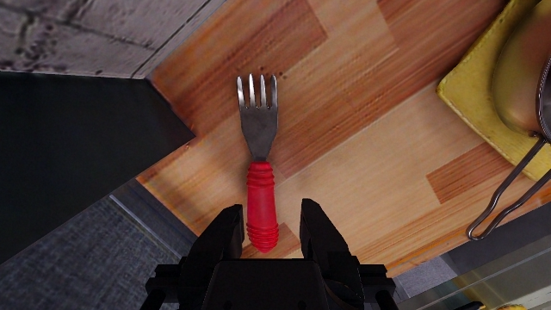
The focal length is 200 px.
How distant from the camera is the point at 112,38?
7.9 centimetres

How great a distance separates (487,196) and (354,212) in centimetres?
10.3

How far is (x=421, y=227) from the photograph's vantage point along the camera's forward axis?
16.6 centimetres

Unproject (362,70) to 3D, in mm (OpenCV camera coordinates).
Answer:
(54, -53, 125)

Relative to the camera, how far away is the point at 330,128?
138 mm

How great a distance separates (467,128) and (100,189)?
0.203m

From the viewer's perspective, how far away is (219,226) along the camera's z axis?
10.1cm

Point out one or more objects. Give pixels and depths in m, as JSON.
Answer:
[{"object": "yellow napkin", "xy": [475, 89], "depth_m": 0.124}, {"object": "silver metal pot", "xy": [513, 71], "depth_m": 0.108}]

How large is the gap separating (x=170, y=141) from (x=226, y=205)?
0.071 m

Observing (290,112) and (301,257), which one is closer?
(290,112)

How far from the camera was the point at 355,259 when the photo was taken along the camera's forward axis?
0.089 meters

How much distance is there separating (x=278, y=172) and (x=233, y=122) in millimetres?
48

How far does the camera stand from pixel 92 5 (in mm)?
62

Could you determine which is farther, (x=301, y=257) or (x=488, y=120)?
(x=301, y=257)

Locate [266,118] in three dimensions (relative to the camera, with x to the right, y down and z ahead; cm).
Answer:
(-0.6, -2.4, 13.3)

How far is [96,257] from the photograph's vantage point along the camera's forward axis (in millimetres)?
158

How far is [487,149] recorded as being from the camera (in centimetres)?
14.3
